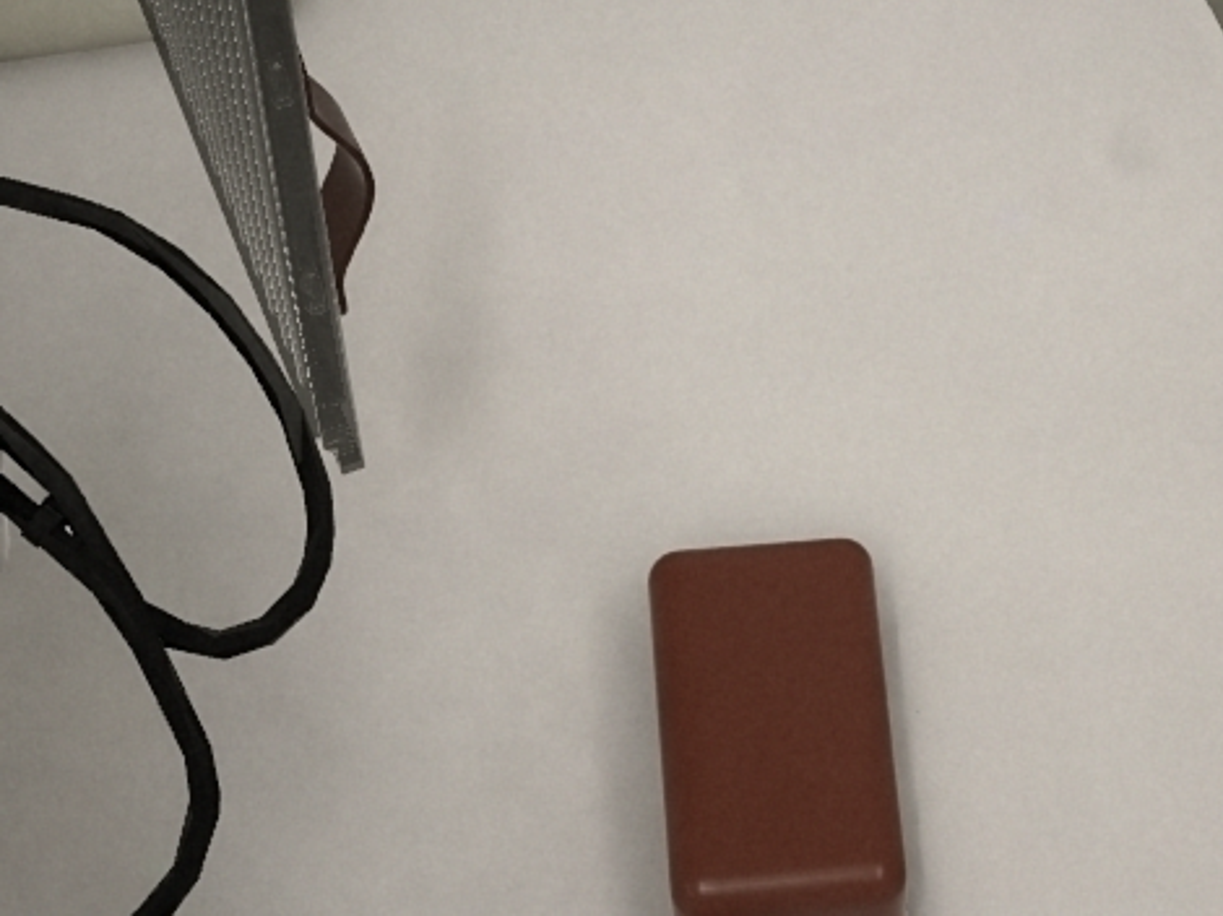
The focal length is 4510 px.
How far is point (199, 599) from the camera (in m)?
1.119
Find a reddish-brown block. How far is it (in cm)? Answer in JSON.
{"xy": [805, 834], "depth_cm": 103.7}
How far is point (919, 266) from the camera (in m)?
1.178
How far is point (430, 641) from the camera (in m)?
1.111
